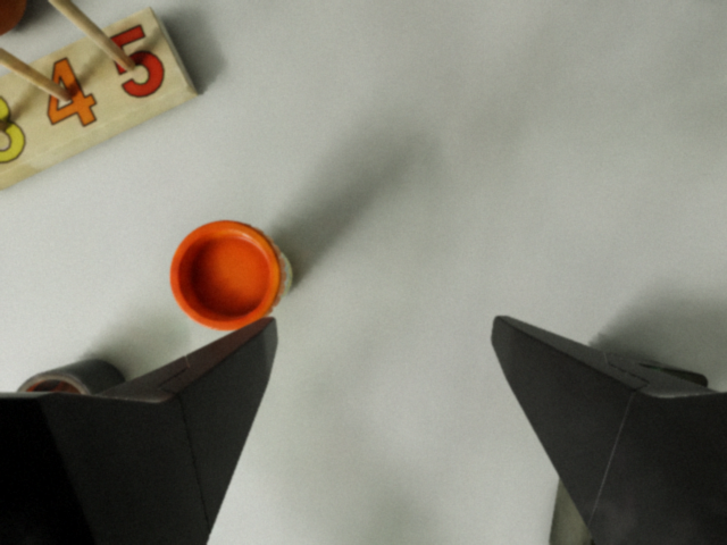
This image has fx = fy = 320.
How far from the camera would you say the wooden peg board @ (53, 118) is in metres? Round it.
0.19 m
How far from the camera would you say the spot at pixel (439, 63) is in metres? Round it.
0.20 m
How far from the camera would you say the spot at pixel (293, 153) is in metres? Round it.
0.20 m
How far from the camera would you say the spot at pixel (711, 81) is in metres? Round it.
0.20 m
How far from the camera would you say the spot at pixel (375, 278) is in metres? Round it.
0.20 m
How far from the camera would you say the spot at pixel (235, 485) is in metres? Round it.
0.20 m
